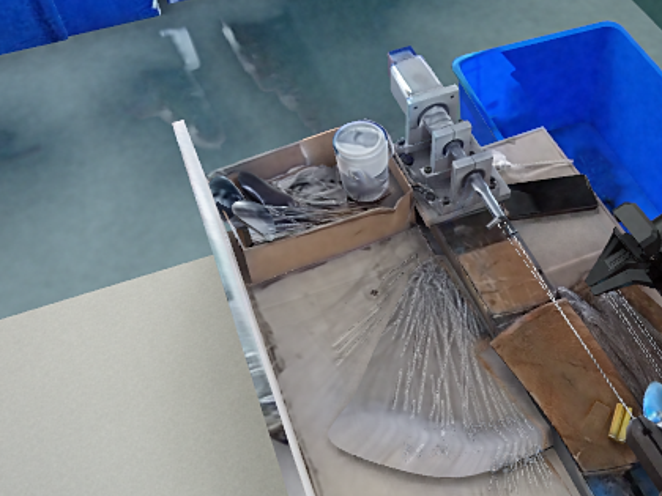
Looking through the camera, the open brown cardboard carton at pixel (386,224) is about 114.5 cm away.
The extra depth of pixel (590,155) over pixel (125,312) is 65.1 cm.
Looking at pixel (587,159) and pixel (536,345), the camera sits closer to pixel (536,345).
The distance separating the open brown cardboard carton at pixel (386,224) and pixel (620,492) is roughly 50.5 cm.
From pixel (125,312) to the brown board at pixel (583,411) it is 68.5 cm.
